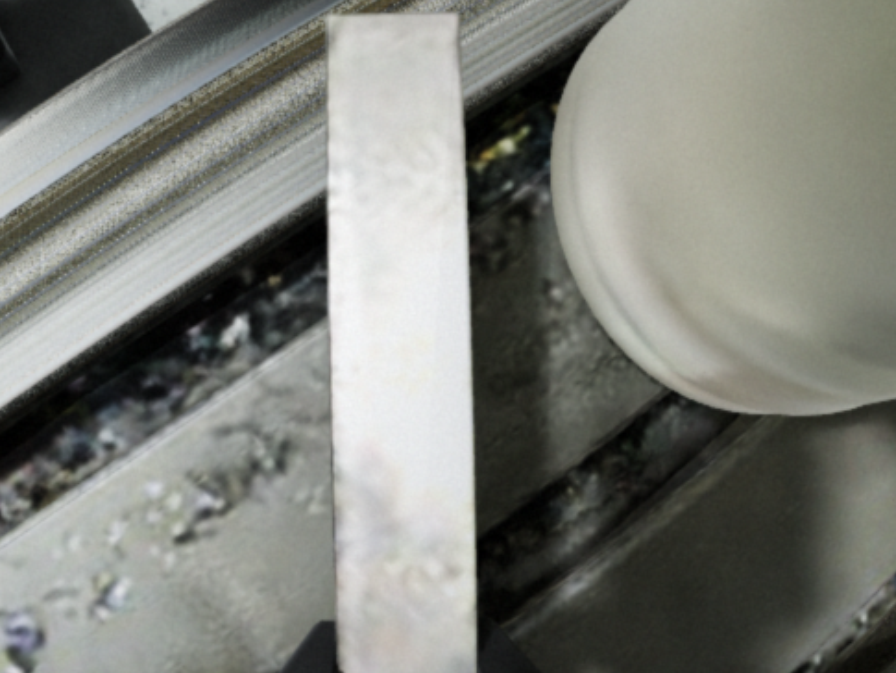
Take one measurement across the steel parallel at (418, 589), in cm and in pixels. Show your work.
True span ≈ 1.4 cm
Edges: (334, 592), (476, 588)
Span in the image = √((476 - 334)² + (592 - 588)²) = 142 px
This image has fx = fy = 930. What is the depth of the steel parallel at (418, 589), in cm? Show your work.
Distance from the camera = focal length · true span / span in the image = 930 · 1.4 / 142 = 9.2 cm
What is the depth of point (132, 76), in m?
0.15
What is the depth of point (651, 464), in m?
0.17
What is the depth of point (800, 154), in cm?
9.4
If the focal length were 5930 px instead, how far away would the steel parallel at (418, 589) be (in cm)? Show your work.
Distance from the camera = focal length · true span / span in the image = 5930 · 1.4 / 142 = 58.5 cm
